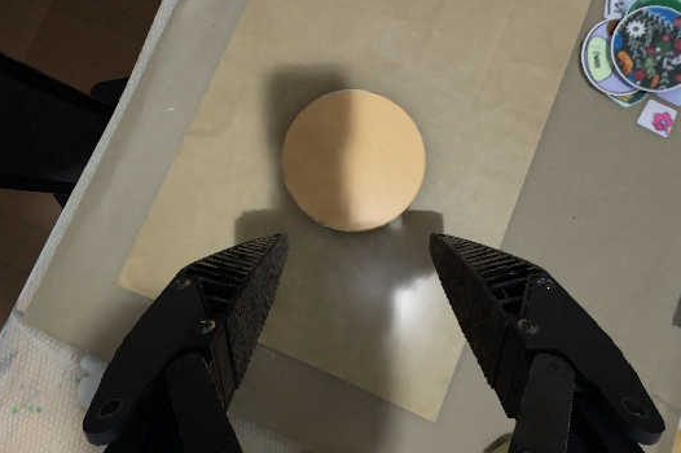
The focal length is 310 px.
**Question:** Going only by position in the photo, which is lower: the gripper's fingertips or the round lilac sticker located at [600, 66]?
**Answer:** the gripper's fingertips

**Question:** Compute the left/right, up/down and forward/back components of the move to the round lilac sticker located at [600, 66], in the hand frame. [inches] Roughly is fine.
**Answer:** 7 to the right; 3 up; 3 forward

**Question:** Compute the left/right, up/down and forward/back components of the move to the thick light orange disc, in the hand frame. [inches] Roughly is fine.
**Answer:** 0 to the right; 1 up; 2 forward

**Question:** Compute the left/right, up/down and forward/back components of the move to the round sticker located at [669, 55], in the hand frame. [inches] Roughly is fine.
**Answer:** 8 to the right; 4 up; 3 forward

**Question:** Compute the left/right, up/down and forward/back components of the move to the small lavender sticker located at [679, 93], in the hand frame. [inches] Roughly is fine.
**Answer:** 9 to the right; 3 up; 3 forward

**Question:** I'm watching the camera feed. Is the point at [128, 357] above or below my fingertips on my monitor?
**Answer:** below

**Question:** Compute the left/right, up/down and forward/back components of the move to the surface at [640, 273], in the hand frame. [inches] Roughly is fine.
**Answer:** 8 to the right; 2 down; 1 forward

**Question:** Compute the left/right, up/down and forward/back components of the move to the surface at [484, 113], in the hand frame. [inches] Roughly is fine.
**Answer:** 4 to the right; 2 up; 3 forward

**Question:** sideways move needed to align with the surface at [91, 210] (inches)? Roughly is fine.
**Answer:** 7 to the left

